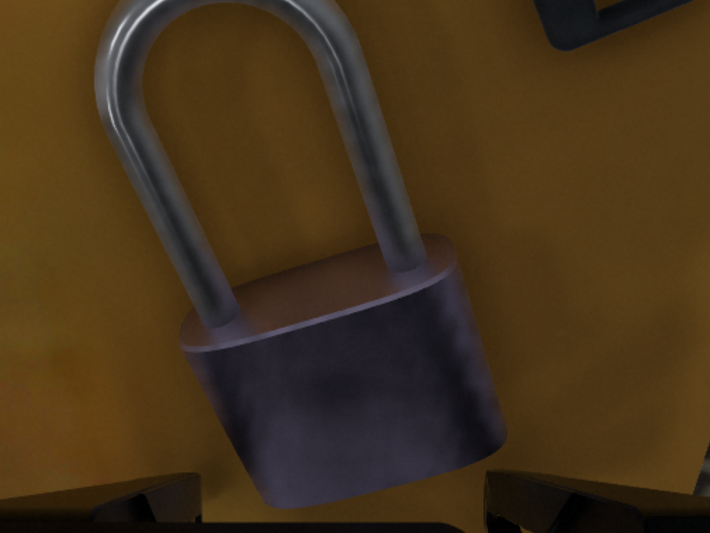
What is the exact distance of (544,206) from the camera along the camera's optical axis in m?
0.150

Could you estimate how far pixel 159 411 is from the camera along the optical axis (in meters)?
0.171

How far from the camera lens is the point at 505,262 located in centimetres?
15.6

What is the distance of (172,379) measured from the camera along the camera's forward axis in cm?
16.7

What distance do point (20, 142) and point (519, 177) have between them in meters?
0.091

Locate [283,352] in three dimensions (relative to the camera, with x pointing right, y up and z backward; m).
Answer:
(-0.013, -0.015, -0.137)

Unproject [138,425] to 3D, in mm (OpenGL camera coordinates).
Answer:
(-49, -36, -173)

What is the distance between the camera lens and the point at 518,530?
0.563 feet

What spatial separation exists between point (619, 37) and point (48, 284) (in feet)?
0.379

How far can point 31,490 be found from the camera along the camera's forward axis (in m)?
0.181

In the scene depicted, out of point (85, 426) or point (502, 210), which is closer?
point (502, 210)

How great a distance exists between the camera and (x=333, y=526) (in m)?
0.100

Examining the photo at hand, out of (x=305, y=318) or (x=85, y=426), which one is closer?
(x=305, y=318)

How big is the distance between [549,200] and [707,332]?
0.049 metres

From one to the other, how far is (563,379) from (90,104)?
11.2 centimetres

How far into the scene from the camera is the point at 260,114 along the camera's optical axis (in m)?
0.137

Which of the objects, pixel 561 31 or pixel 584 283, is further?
pixel 584 283
